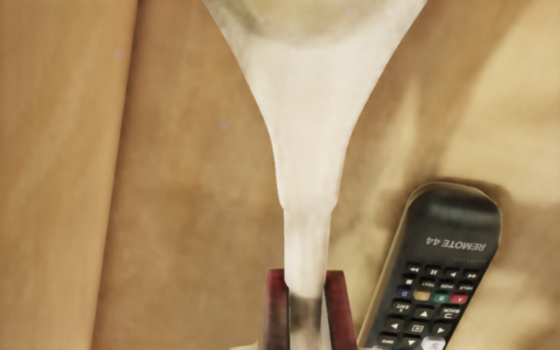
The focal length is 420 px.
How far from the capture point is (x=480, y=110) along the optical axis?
17.3 cm

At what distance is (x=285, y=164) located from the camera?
0.093 m

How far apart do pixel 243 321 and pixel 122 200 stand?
0.094 m

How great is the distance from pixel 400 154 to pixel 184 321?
0.144m

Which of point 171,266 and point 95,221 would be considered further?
point 171,266

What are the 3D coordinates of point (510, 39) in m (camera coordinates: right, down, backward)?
(0.088, -0.052, -0.160)

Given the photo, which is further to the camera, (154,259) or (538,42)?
(154,259)

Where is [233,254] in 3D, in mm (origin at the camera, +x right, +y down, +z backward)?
(-23, 39, -205)

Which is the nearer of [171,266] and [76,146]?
[76,146]

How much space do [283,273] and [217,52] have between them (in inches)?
3.44

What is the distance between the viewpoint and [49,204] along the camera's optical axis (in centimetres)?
11.4

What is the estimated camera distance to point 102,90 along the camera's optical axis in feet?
0.442

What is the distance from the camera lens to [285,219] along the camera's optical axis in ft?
0.354

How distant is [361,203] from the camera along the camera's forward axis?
0.193 meters

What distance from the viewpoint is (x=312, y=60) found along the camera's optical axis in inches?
3.13

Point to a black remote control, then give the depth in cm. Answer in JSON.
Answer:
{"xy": [437, 240], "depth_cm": 17.5}

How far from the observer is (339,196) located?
19.1 cm

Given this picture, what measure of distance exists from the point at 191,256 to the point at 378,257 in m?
0.093
